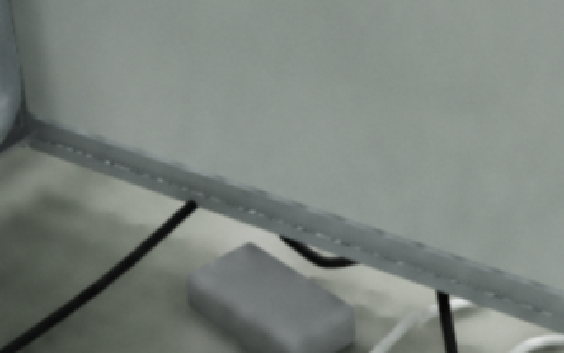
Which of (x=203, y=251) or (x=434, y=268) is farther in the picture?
(x=203, y=251)

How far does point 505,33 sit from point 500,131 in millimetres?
61

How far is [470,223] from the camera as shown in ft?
2.576

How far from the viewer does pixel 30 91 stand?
964mm

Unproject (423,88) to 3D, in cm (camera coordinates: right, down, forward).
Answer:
(8.2, -5.1, 76.0)

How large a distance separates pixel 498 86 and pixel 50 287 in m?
0.366

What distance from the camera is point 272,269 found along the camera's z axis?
0.880 metres

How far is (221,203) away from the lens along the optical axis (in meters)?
0.896

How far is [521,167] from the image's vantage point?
74.5 cm

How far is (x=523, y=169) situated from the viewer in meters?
0.745

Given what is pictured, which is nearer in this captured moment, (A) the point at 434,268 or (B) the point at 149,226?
(A) the point at 434,268

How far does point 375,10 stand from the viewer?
75.5 cm

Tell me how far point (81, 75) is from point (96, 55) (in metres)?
0.025

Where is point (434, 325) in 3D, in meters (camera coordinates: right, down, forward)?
(0.102, 0.100, 0.871)

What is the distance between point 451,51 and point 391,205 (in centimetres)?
12.1

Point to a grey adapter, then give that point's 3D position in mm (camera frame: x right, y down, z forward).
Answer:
(235, 286), at (-31, 72, 866)

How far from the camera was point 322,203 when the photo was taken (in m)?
0.849
